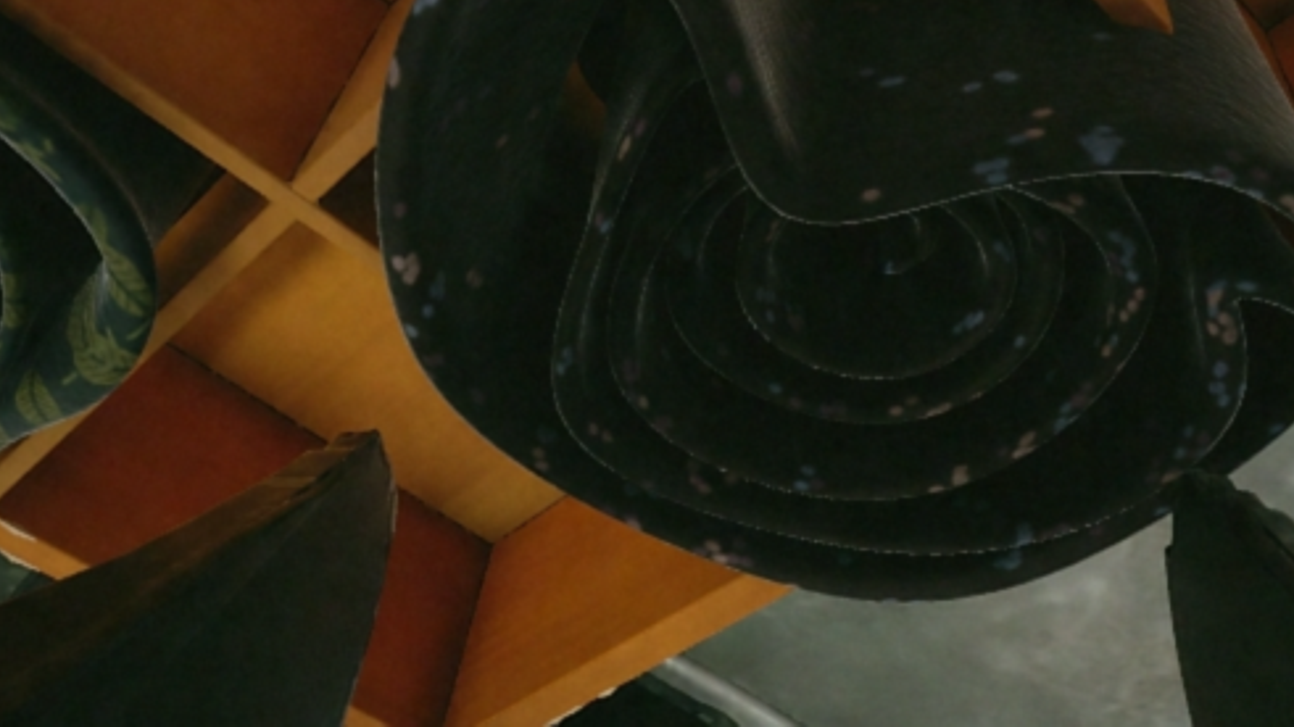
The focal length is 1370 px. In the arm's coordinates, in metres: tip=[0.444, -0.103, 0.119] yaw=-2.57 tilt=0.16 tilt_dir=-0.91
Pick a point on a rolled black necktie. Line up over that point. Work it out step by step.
Rolled black necktie: pixel (973, 275)
Where the gripper would land: (803, 87)
Error right in the image ≈ 0.022 m
Error up in the image ≈ 0.003 m
Image right, in the arm's axes = (cos(yaw), sin(yaw)) = (cos(-2.57), sin(-2.57)) = (-0.841, -0.541)
Image up, in the arm's axes = (-sin(yaw), cos(yaw)) = (0.541, -0.841)
Move = error right × image right + error up × image up = 0.022 × (-0.841, -0.541) + 0.003 × (0.541, -0.841) = (-0.017, -0.014) m
Target = tip + move = (0.444, -0.103) + (-0.017, -0.014) = (0.427, -0.117) m
Length of the move = √((-0.017)² + (-0.014)²) = 0.022 m
Lined up before moving (within 0.02 m)? 0.022 ≥ 0.02, so no
